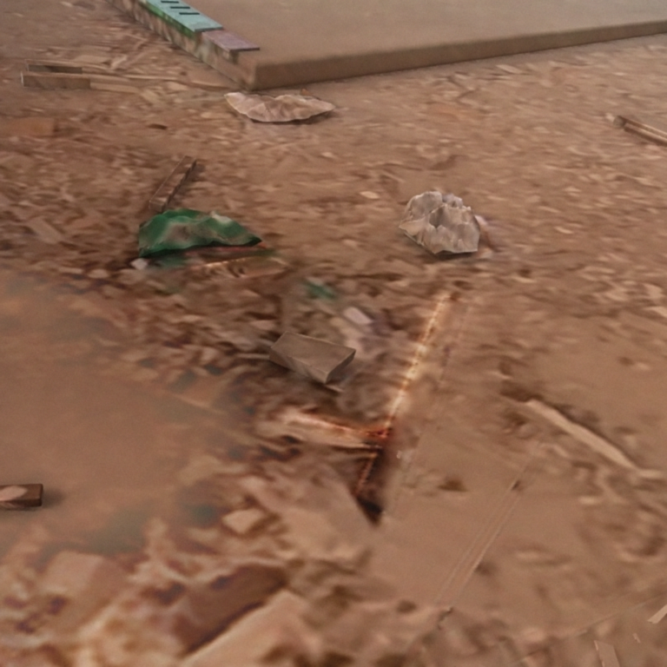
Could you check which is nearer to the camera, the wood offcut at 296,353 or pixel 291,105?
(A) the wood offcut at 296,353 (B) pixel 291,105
(A)

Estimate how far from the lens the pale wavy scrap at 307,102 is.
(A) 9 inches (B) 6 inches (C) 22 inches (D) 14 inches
(C)

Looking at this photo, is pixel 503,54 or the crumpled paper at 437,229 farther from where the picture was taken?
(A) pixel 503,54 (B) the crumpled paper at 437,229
(A)

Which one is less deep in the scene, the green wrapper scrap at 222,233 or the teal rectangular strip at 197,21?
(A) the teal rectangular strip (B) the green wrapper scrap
(B)

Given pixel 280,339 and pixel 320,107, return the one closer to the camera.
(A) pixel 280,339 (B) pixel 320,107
(A)

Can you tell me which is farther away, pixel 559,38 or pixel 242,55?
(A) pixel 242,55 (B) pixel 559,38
(B)

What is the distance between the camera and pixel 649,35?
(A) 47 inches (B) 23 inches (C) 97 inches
(A)

